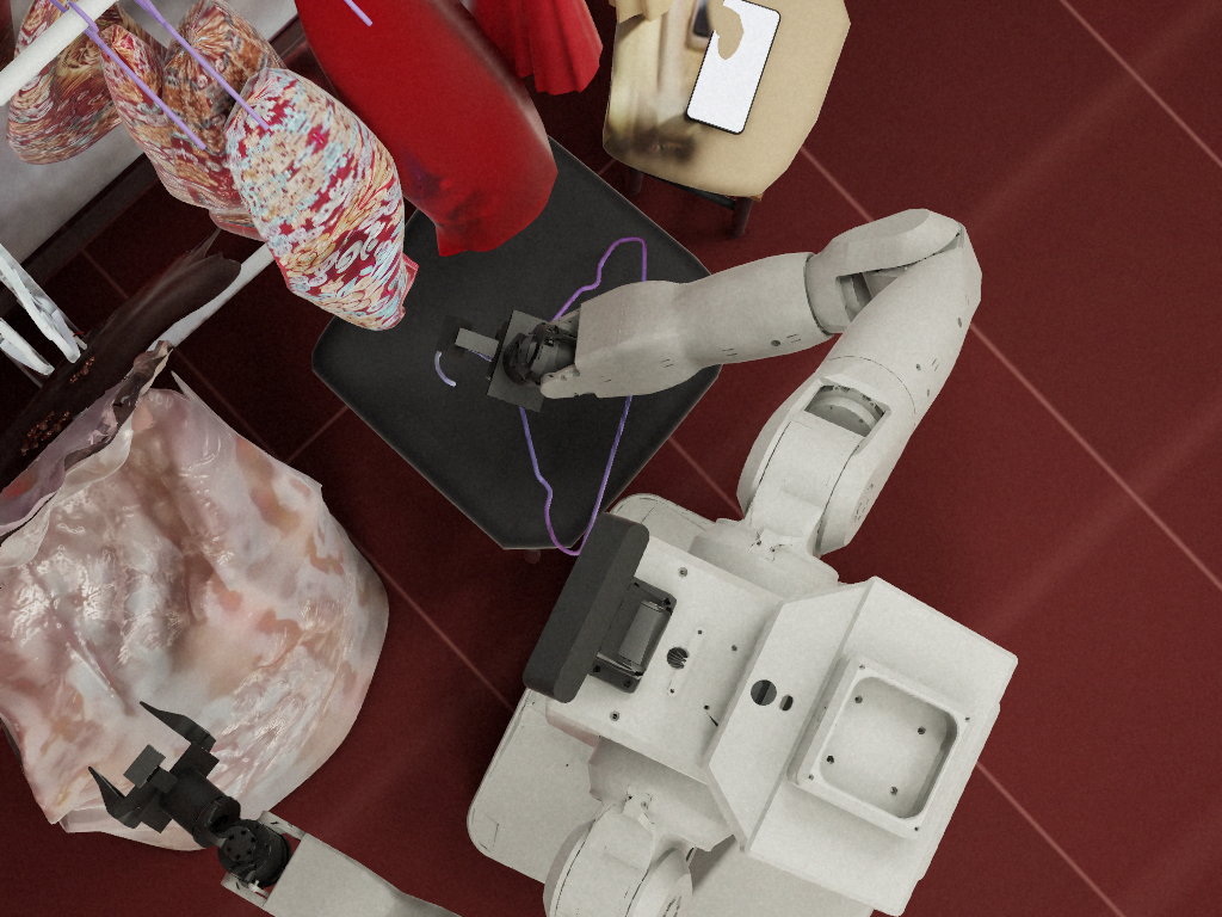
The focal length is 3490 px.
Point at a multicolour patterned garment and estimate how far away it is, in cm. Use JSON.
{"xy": [325, 225], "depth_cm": 354.9}
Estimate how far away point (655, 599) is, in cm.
316.6
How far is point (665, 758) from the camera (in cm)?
321.9
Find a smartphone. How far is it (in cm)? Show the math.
Location: (723, 87)
Edges: (704, 55), (762, 74)
Size in the image = sqrt((762 - 704)^2 + (74 - 55)^2) = 61 px
Actual size: about 7.5 cm
Distance = focal length * actual size / size in the image = 3490 * 7.5 / 61 = 429.1 cm
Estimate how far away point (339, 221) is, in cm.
356.7
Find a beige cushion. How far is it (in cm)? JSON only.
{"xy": [816, 37], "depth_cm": 428.6}
